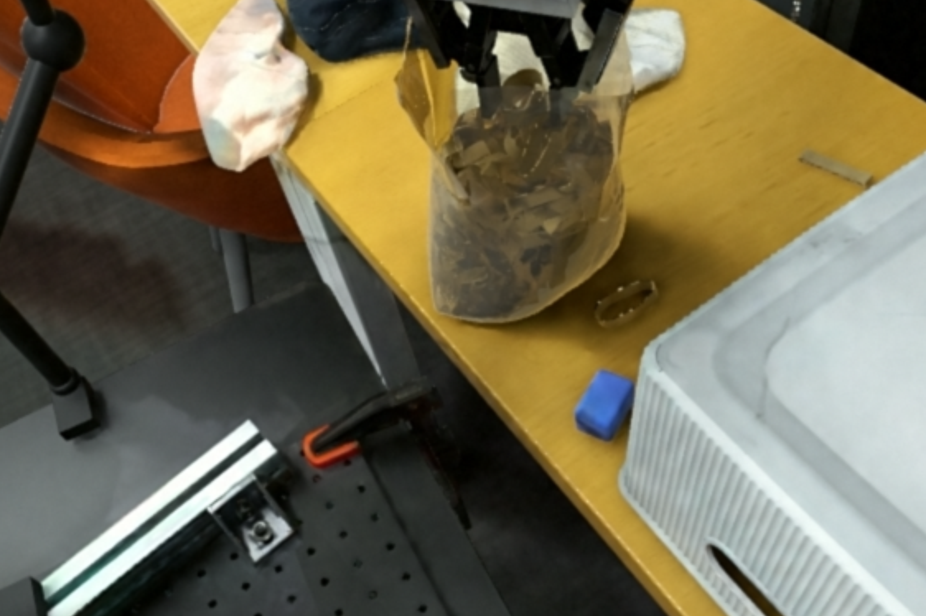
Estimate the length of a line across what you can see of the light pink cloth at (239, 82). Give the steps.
Actual size ≈ 11.7 cm
Edge pixels: (196, 103), (297, 56)
Size in pixels = √((297 − 196)² + (103 − 56)²) = 111 px
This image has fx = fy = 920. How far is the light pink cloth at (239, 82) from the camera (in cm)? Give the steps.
Depth = focal length × actual size / size in pixels = 920 × 11.7 / 111 = 97.0 cm
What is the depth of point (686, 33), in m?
0.886
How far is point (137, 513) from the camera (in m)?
0.644
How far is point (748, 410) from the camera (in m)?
0.485
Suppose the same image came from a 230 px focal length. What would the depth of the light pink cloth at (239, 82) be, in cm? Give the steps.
Depth = focal length × actual size / size in pixels = 230 × 11.7 / 111 = 24.2 cm
